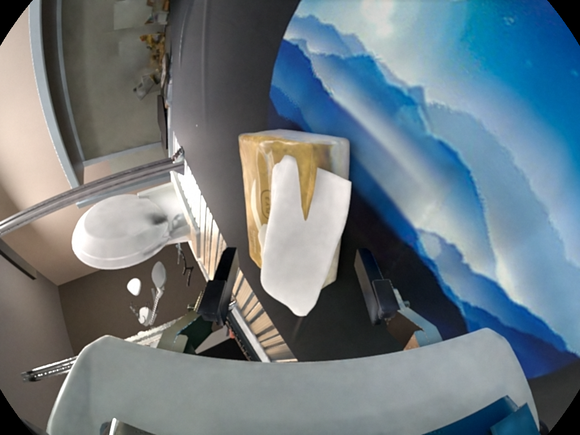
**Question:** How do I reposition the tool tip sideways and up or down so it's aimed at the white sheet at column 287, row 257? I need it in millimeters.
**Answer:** 7 mm left, 8 mm down

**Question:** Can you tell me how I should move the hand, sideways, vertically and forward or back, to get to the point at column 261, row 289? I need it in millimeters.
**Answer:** 56 mm left, 202 mm down, 168 mm forward

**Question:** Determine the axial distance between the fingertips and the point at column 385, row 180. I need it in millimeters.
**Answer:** 17 mm

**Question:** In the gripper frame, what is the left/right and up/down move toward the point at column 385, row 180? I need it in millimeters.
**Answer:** 62 mm right, 52 mm up

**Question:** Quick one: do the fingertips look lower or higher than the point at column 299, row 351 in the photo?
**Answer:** higher

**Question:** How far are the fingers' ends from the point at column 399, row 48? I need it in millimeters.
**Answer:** 158 mm

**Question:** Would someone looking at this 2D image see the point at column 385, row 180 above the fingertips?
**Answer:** yes

